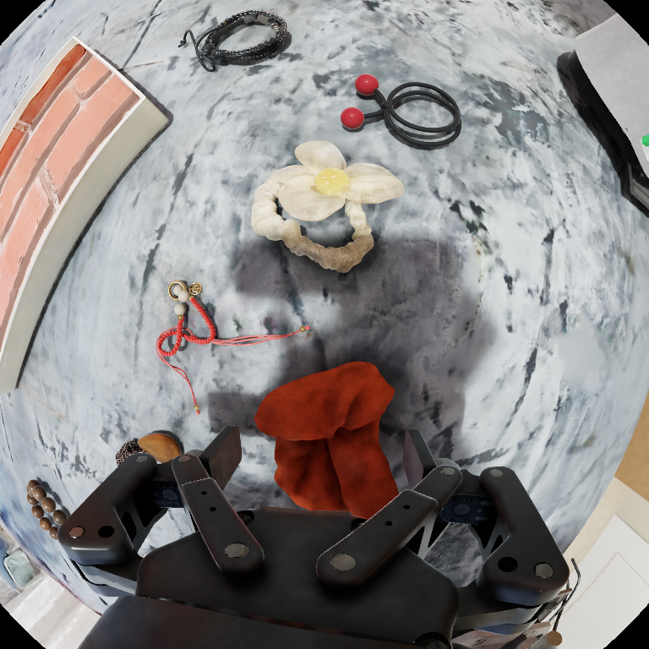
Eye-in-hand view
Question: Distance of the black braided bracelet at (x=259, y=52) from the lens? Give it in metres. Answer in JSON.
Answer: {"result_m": 0.145}

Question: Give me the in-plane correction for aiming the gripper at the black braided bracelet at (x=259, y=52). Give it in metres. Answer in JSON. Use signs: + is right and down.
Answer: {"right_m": -0.047, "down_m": -0.257}

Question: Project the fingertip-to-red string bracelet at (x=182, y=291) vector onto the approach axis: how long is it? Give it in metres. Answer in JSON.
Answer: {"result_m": 0.007}

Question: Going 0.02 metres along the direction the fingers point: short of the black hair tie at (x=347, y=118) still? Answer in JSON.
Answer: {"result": false}

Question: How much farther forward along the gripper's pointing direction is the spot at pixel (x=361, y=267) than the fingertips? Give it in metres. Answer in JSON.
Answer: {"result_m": 0.015}

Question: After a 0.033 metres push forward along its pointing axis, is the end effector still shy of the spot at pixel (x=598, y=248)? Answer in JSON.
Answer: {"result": false}

